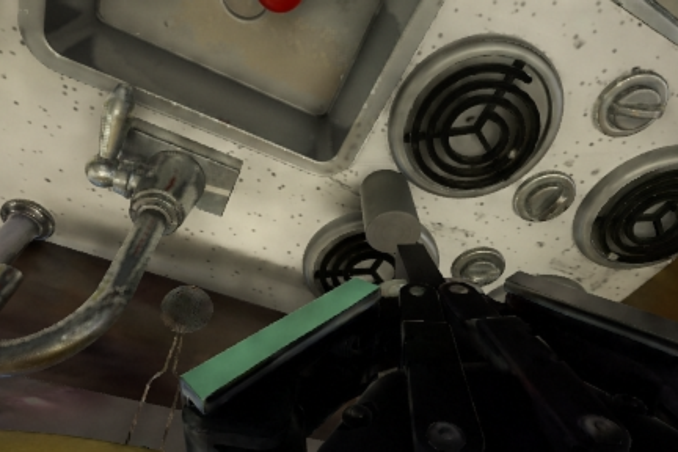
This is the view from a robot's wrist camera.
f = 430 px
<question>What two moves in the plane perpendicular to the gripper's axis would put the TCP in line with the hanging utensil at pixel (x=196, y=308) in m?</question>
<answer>0.139 to the left, 0.112 down</answer>
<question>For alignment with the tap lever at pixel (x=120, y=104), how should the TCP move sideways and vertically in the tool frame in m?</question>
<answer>0.173 to the left, 0.049 up</answer>
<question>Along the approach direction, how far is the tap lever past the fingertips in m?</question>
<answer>0.152</answer>
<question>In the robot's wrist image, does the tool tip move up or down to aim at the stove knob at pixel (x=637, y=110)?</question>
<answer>up</answer>
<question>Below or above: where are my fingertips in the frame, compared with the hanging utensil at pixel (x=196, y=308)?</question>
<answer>above</answer>
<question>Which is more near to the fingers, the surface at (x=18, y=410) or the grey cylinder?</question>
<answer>grey cylinder</answer>
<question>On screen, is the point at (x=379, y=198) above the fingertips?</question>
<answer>yes</answer>
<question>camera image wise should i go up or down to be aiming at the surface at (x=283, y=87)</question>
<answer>up</answer>
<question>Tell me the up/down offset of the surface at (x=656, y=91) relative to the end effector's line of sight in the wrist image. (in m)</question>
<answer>0.055 up</answer>
